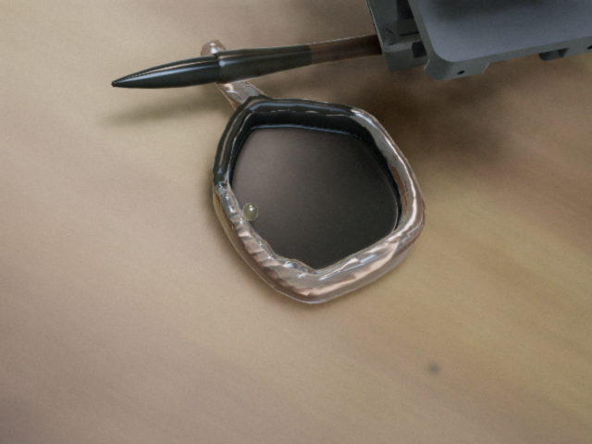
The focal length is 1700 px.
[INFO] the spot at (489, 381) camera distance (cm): 56.5
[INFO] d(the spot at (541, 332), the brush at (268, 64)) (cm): 13.2
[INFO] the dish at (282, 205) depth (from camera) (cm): 57.9
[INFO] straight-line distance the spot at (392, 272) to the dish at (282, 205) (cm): 4.4
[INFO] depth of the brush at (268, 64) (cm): 59.6
